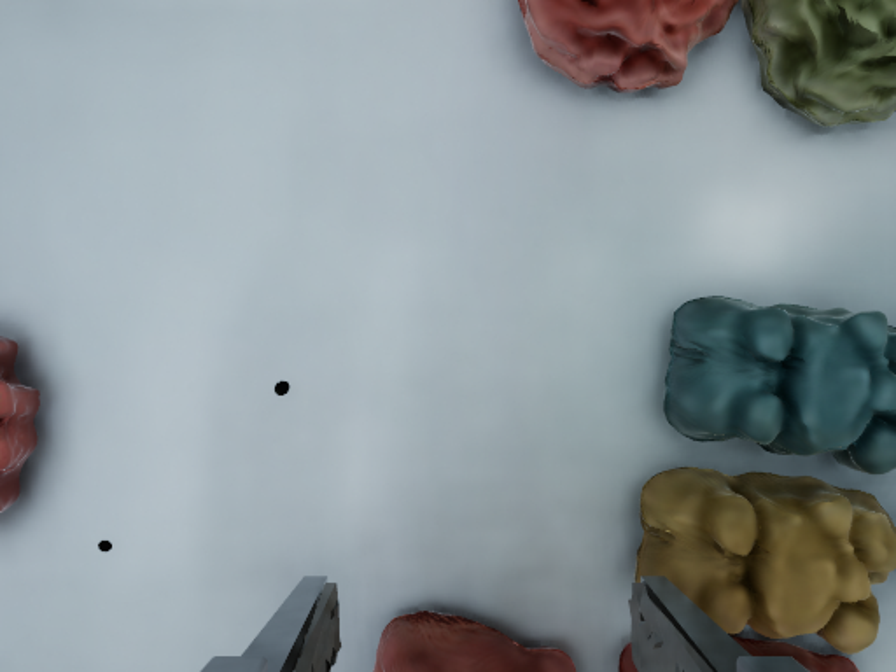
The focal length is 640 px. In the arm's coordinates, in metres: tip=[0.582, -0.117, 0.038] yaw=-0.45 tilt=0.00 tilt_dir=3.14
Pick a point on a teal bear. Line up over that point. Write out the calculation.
Teal bear: at (788, 352)
Spot straight below the gripper: (476, 558)
Gap right in the picture ≈ 0.064 m
Gap up in the picture ≈ 0.050 m
Picture right, in the arm's axes = (cos(yaw), sin(yaw)) = (cos(-0.45), sin(-0.45)) = (0.900, -0.435)
Picture up, in the arm's axes = (-sin(yaw), cos(yaw)) = (0.435, 0.900)
Move = gap right * picture right + gap up * picture up = 0.064 * (0.900, -0.435) + 0.050 * (0.435, 0.900) = (0.079, 0.017) m
New position = tip + move = (0.582, -0.117) + (0.079, 0.017) = (0.661, -0.100) m
Length of the move = sqrt(0.079^2 + 0.017^2) = 0.081 m
Lined up to begin with (within 0.02 m)? 0.081 >= 0.02, so no
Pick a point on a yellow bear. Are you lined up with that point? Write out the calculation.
Yellow bear: at (693, 525)
Spot straight below the gripper: (476, 558)
Gap right in the picture ≈ 0.046 m
Gap up in the picture ≈ 0.012 m
Picture right, in the arm's axes = (cos(yaw), sin(yaw)) = (cos(-0.45), sin(-0.45)) = (0.900, -0.435)
Picture up, in the arm's axes = (-sin(yaw), cos(yaw)) = (0.435, 0.900)
Move = gap right * picture right + gap up * picture up = 0.046 * (0.900, -0.435) + 0.012 * (0.435, 0.900) = (0.047, -0.009) m
New position = tip + move = (0.582, -0.117) + (0.047, -0.009) = (0.629, -0.126) m
Length of the move = sqrt(0.047^2 + (-0.009)^2) = 0.048 m
Lined up (within 0.02 m)? 0.048 >= 0.02, so no
